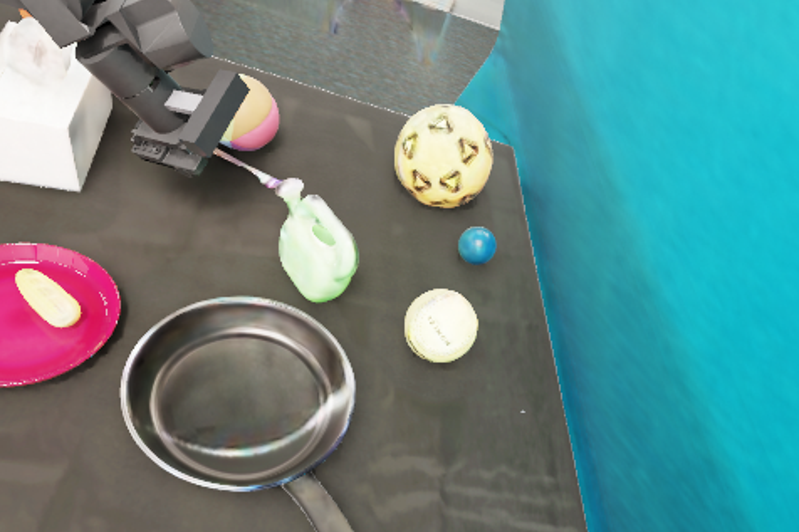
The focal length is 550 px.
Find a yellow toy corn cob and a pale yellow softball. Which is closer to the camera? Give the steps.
Yellow toy corn cob: pixel (49, 296), depth ≈ 57.1 cm
Pale yellow softball: pixel (427, 331), depth ≈ 66.5 cm
Compare the depths: 57.1 < 66.5
Closer: yellow toy corn cob
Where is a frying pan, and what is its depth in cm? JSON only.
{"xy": [250, 398], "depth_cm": 60.9}
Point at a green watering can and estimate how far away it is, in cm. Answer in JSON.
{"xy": [324, 266], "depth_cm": 67.3}
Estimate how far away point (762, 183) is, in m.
0.433
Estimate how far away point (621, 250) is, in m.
0.625
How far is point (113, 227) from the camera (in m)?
0.696
